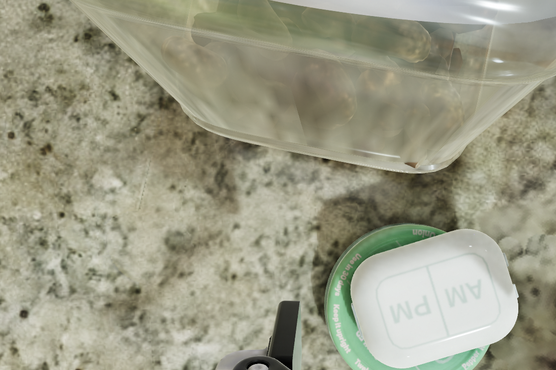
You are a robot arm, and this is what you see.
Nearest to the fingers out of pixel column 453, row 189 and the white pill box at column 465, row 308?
The white pill box at column 465, row 308.
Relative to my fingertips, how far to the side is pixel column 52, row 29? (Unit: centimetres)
16.4 cm to the left.
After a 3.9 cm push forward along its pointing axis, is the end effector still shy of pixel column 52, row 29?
Yes.
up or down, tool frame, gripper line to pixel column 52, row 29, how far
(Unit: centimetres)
9.9 cm up.
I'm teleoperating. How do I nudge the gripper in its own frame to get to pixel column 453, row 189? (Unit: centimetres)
2.0 cm to the right, 3.0 cm up, 6.5 cm forward.
